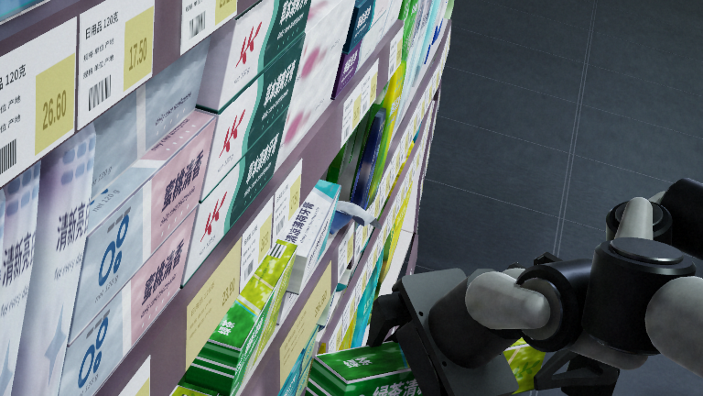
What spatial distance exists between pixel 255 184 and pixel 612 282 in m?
0.262

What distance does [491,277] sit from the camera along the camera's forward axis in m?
0.970

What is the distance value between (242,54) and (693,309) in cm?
30.4

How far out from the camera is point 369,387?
1031 millimetres

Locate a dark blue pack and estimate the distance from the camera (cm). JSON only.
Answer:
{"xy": [375, 135], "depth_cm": 164.1}

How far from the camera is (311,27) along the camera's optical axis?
3.446ft

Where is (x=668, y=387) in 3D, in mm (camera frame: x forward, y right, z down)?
(3010, 670, 399)

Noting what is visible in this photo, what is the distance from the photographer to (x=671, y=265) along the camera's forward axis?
881mm

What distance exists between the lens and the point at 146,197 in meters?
0.707

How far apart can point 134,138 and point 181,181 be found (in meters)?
0.074

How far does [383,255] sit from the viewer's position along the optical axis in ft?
7.908

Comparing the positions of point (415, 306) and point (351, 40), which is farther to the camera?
point (351, 40)

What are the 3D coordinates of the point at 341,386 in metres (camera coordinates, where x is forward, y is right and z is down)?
(1.018, -0.007, 0.134)

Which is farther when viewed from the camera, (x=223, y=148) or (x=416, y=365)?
(x=416, y=365)

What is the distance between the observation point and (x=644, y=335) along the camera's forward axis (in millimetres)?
879

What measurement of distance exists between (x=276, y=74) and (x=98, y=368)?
30.0 cm

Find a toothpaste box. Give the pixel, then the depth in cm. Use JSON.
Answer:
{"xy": [174, 171], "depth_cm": 74.8}

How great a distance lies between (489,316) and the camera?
3.139ft

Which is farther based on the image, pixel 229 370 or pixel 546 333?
pixel 229 370
